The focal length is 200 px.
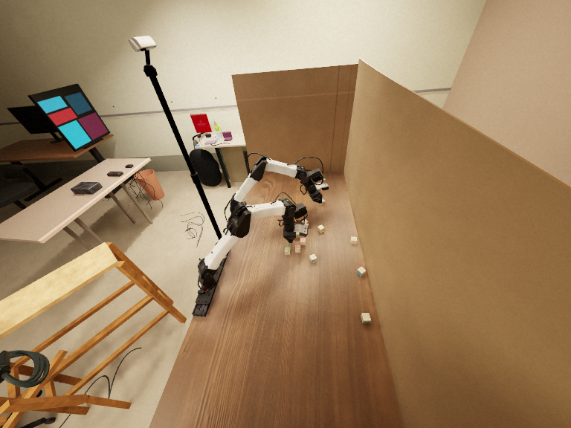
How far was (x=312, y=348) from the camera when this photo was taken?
0.778m

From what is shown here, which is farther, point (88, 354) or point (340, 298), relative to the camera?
point (88, 354)

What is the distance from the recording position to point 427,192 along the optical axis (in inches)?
19.67

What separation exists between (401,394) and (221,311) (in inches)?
28.38

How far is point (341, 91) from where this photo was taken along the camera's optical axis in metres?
1.311

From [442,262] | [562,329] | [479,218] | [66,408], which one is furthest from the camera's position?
[66,408]

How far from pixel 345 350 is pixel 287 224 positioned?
22.69 inches

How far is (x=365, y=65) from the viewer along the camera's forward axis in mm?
1044

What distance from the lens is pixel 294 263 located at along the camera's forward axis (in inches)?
41.96

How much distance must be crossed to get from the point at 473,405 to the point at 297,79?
1551mm

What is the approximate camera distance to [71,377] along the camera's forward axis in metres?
1.327

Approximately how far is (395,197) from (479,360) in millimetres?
461

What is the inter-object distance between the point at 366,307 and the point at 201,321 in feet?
2.367

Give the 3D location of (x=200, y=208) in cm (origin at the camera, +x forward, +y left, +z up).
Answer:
(267.7, 113.4, 7.4)

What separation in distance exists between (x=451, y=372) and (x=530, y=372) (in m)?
0.187

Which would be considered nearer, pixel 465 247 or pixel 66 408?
pixel 465 247

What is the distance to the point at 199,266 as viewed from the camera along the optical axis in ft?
3.005

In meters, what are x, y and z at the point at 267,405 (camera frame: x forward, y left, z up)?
(0.670, 0.061, -0.638)

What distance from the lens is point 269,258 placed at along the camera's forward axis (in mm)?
1104

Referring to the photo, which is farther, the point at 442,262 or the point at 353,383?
the point at 353,383

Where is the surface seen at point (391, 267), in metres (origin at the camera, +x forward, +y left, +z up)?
(0.714, -0.376, -0.189)

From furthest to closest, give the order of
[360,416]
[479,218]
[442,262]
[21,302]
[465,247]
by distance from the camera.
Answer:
[21,302]
[360,416]
[442,262]
[465,247]
[479,218]

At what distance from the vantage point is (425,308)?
0.506m
